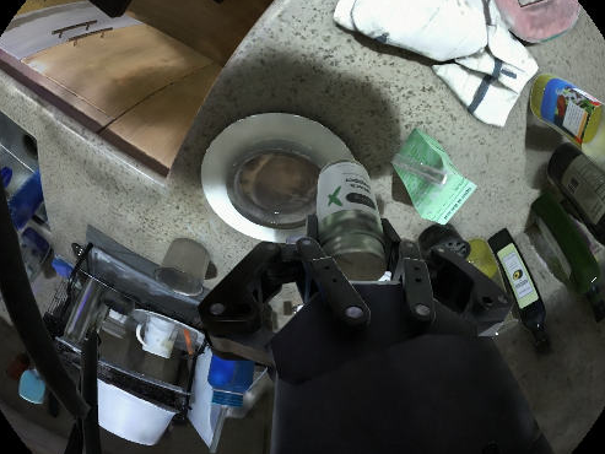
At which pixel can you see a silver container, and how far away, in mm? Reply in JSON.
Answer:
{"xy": [176, 266], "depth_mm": 391}

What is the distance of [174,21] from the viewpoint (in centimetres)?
72.2

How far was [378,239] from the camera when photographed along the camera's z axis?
13.6 centimetres

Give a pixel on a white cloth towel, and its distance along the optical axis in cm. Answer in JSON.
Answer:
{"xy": [392, 17], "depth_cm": 15.4}

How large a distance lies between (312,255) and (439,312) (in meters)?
0.063

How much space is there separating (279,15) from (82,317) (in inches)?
28.45

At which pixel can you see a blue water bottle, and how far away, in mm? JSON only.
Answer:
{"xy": [221, 374], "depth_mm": 378}

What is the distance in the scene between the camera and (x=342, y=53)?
0.701 ft

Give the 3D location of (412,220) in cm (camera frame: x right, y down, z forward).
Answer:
(18.9, -1.1, 38.8)

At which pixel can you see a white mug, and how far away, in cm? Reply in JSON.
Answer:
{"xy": [152, 344], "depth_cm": 51.4}

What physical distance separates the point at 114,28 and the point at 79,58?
32.1cm

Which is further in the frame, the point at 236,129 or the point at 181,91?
the point at 181,91

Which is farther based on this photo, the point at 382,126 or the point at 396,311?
the point at 382,126

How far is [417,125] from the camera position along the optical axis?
10.57 inches

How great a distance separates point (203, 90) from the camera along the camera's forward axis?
0.632 m

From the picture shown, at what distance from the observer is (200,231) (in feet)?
1.403

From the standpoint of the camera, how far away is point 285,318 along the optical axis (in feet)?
2.292

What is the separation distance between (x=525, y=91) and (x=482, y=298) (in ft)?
1.106

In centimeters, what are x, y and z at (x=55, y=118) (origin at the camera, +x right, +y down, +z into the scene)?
(-43.3, -18.8, 23.9)

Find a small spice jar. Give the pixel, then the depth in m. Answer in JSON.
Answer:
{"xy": [346, 193], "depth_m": 0.157}

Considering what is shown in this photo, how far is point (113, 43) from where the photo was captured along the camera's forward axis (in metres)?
0.447

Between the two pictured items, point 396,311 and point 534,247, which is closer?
point 396,311

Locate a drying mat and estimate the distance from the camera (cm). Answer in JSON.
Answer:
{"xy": [141, 261], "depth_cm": 51.9}
